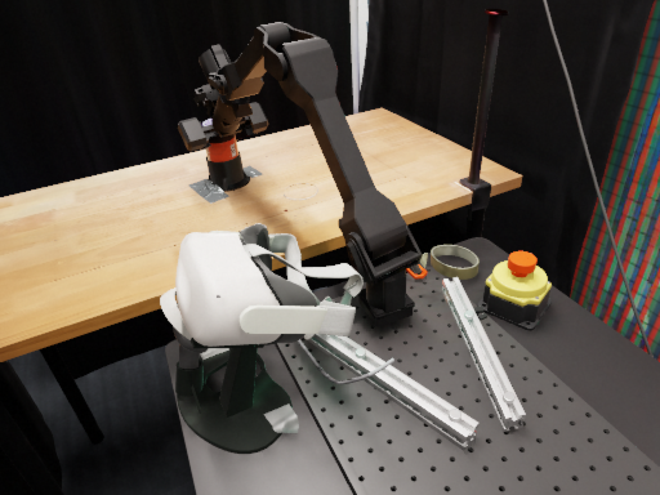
[INFO] the black holder at (226,181)/the emergency stop button at (517,276) closer to camera: the emergency stop button
[INFO] excess range of pixel (257,41) relative to the white vr headset at (241,311): 22 centimeters
[INFO] real distance the white vr headset at (241,311) to the emergency stop button at (517,276): 43 centimeters
[INFO] pixel (563,317)/pixel (518,116) farther from lens: pixel (518,116)
[INFO] pixel (563,317) / the black holder at (226,181) distance: 76 centimeters
[INFO] measured depth of pixel (512,226): 137 centimeters
